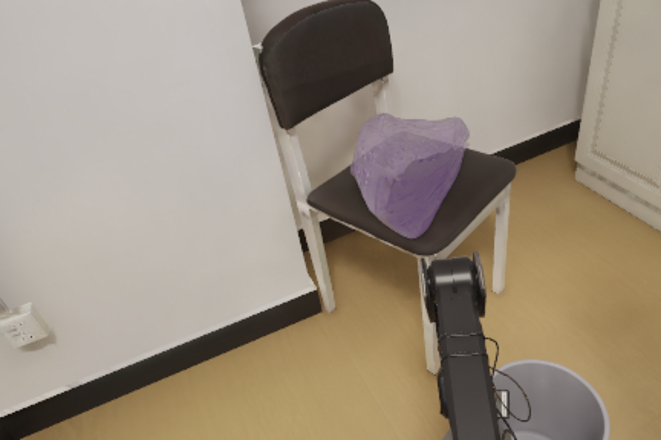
[INFO] the purple plastic bag width estimate: 0.23 m
[INFO] distance camera to the purple plastic bag: 1.23 m
